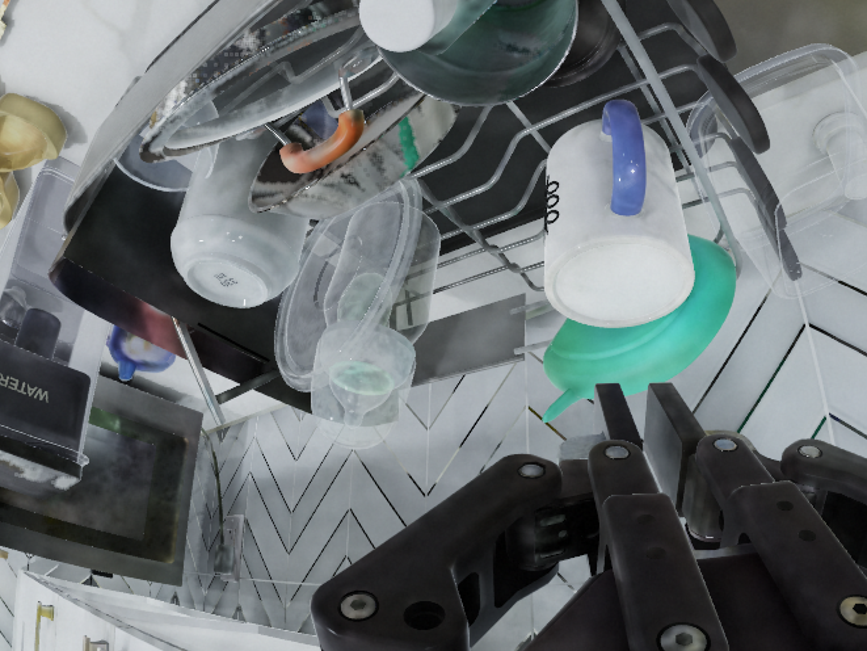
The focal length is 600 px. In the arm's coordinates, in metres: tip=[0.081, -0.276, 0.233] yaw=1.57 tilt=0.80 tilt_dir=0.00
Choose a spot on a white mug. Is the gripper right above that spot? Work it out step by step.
White mug: at (601, 252)
Where the gripper would land: (578, 12)
Error right in the image: about 0.012 m
Error up in the image: about -0.085 m
Image right, in the arm's axes = (cos(yaw), sin(yaw)) = (cos(1.57), sin(1.57)) = (0.001, 1.000)
Image up, in the arm's axes = (-sin(yaw), cos(yaw)) = (-1.000, 0.001)
Move = error right * image right + error up * image up = 0.012 * (0.001, 1.000) + (-0.085) * (-1.000, 0.001) = (0.085, 0.012) m
Goal = tip + move = (0.081, -0.276) + (0.085, 0.012) = (0.166, -0.264) m
Length of the move = sqrt(0.085^2 + 0.012^2) = 0.086 m
Lined up (within 0.02 m)? 0.086 >= 0.02, so no
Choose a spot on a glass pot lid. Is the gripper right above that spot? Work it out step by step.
Glass pot lid: at (262, 68)
Where the gripper would land: (578, 12)
Error right in the image: about -0.121 m
Error up in the image: about 0.036 m, after correcting for the viewing angle (in raw pixels, the point is below the landing spot)
Image right, in the arm's axes = (cos(yaw), sin(yaw)) = (cos(1.57), sin(1.57)) = (0.001, 1.000)
Image up, in the arm's axes = (-sin(yaw), cos(yaw)) = (-1.000, 0.001)
Move = error right * image right + error up * image up = -0.121 * (0.001, 1.000) + 0.036 * (-1.000, 0.001) = (-0.036, -0.121) m
Goal = tip + move = (0.081, -0.276) + (-0.036, -0.121) = (0.045, -0.397) m
Length of the move = sqrt((-0.036)^2 + (-0.121)^2) = 0.126 m
Lined up (within 0.02 m)? 0.126 >= 0.02, so no
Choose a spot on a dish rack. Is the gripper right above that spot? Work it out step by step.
Dish rack: at (106, 205)
Where the gripper would land: (578, 12)
Error right in the image: about -0.277 m
Error up in the image: about -0.070 m
Image right, in the arm's axes = (cos(yaw), sin(yaw)) = (cos(1.57), sin(1.57)) = (0.001, 1.000)
Image up, in the arm's axes = (-sin(yaw), cos(yaw)) = (-1.000, 0.001)
Move = error right * image right + error up * image up = -0.277 * (0.001, 1.000) + (-0.070) * (-1.000, 0.001) = (0.070, -0.277) m
Goal = tip + move = (0.081, -0.276) + (0.070, -0.277) = (0.151, -0.553) m
Length of the move = sqrt(0.070^2 + (-0.277)^2) = 0.286 m
Lined up (within 0.02 m)? 0.286 >= 0.02, so no
